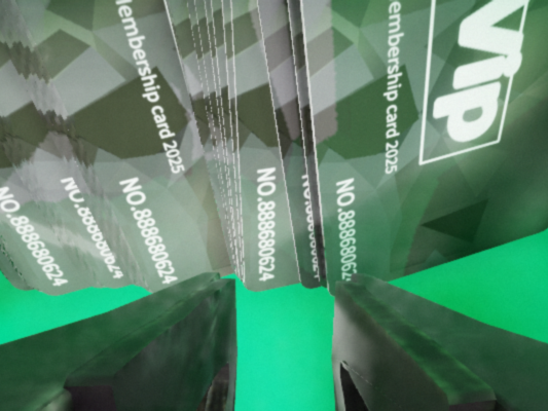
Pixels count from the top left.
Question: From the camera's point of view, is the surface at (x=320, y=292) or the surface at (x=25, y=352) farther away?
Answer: the surface at (x=320, y=292)

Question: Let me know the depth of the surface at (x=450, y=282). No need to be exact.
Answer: 10 cm

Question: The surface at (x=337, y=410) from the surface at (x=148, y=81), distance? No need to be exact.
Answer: 6 cm

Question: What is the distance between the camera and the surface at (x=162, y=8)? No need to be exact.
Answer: 7 cm

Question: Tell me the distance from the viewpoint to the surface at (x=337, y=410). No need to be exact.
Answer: 7 cm

